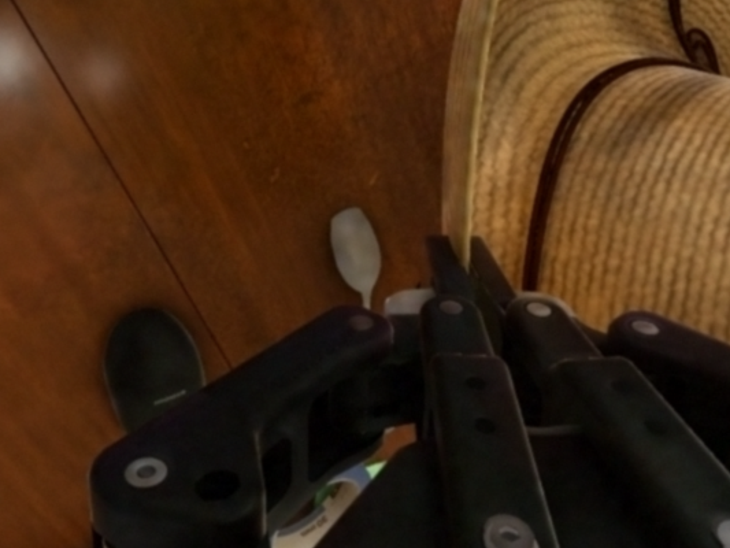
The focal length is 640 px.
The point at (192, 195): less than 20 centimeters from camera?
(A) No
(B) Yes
(A)
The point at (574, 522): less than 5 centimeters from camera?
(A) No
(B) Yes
(A)
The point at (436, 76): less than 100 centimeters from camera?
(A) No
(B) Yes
(B)
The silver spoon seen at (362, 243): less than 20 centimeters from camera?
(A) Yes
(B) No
(B)
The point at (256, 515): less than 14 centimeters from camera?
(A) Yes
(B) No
(A)
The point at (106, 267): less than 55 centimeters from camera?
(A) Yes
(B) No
(A)
